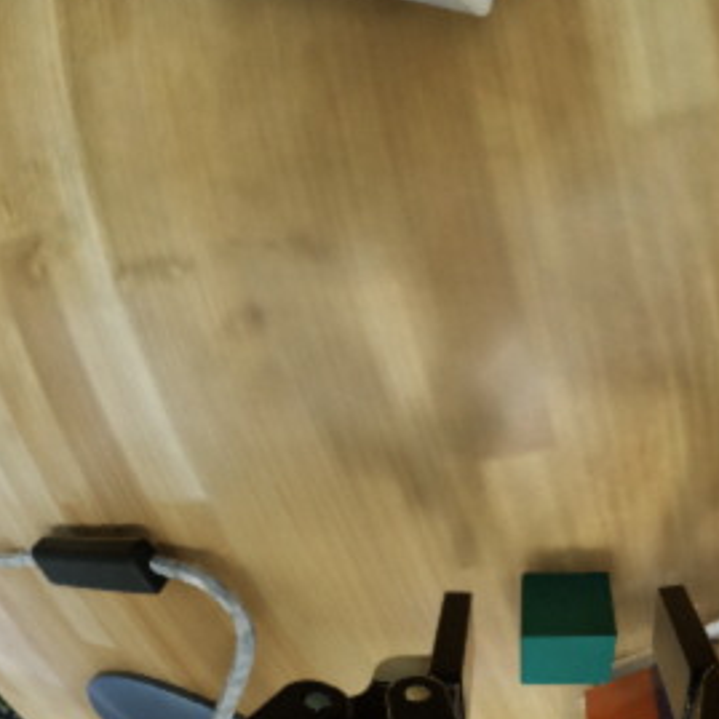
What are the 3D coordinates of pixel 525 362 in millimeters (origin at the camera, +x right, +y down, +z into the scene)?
(38, 1, 138)

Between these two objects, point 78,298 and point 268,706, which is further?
point 78,298

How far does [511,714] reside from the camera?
0.680 ft

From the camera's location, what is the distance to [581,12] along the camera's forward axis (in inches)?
3.94

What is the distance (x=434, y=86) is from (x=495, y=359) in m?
0.064

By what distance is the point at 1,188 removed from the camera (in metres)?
0.164

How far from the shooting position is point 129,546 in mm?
199

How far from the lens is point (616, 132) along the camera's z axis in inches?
4.29

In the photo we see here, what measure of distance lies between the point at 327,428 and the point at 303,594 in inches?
2.84

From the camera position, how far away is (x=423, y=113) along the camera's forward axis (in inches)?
4.68

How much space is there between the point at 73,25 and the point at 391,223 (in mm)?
103

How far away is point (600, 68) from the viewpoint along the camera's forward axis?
0.104m

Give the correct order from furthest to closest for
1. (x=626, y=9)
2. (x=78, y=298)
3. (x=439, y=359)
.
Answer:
(x=78, y=298), (x=439, y=359), (x=626, y=9)

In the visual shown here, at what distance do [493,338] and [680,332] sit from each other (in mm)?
44

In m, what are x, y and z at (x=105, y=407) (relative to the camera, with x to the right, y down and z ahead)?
(-0.081, 0.019, 0.185)

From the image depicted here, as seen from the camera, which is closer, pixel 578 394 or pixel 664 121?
pixel 664 121

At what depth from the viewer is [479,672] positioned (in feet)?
0.645

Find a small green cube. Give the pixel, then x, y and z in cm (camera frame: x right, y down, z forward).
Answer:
[559,650], at (4.7, 8.1, 14.6)

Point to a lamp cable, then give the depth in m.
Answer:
(100, 573), 0.204 m
